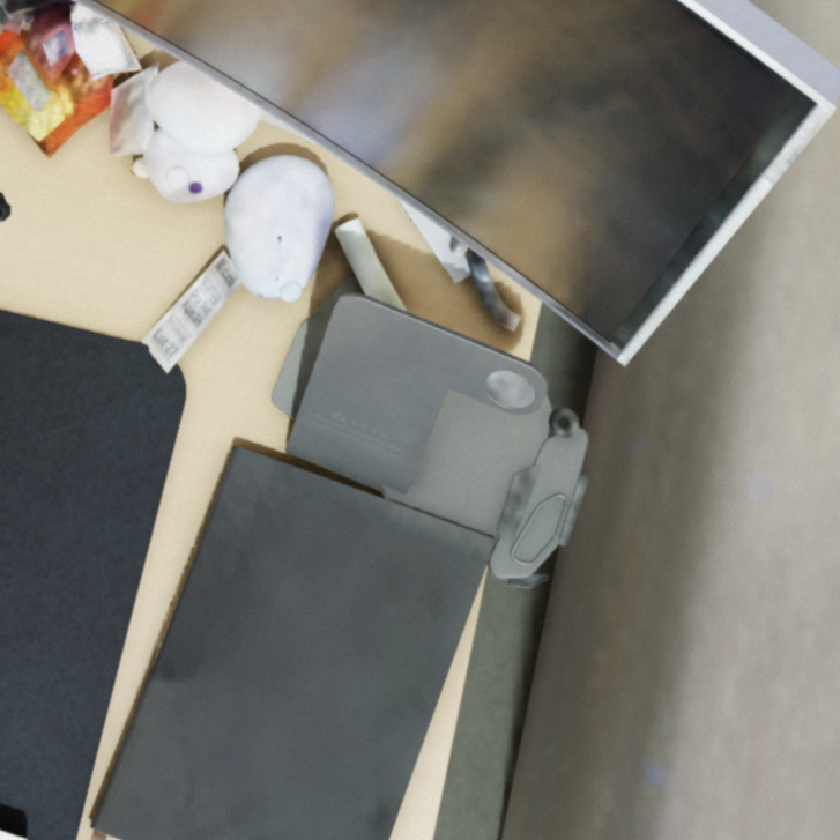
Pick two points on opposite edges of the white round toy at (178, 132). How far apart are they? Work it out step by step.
Real size ~ 8.4 cm
Opposite edges: (111, 92), (238, 169)
Size in the image = sqrt((238 - 111)**2 + (169 - 92)**2) = 149 px
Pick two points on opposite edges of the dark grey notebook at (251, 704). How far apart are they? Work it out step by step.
Real size ~ 14.7 cm
Opposite edges: (147, 667), (415, 763)
Size in the image = sqrt((415 - 147)**2 + (763 - 667)**2) = 285 px
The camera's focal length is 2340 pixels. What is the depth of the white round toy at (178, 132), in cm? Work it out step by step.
Depth = focal length * real size / size in the image = 2340 * 8.4 / 149 = 131.9 cm
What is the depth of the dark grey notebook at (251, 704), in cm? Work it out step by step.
Depth = focal length * real size / size in the image = 2340 * 14.7 / 285 = 120.7 cm
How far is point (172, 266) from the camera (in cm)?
128.1
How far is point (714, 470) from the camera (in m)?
1.304
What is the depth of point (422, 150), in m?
1.110
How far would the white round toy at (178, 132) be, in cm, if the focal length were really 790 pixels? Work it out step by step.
Depth = focal length * real size / size in the image = 790 * 8.4 / 149 = 44.5 cm
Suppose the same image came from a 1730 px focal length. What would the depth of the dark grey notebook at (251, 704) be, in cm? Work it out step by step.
Depth = focal length * real size / size in the image = 1730 * 14.7 / 285 = 89.2 cm
